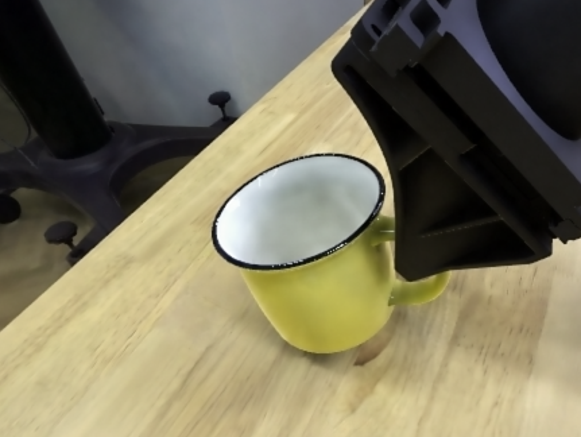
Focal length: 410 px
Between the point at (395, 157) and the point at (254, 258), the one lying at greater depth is the point at (254, 258).
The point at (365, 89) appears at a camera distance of 13.8 cm.
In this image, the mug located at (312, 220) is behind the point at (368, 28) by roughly 15.9 cm.
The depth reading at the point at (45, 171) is 146.9 cm.
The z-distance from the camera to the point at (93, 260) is 38.6 cm.
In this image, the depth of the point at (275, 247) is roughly 27.9 cm.
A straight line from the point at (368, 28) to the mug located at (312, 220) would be 16.8 cm long.
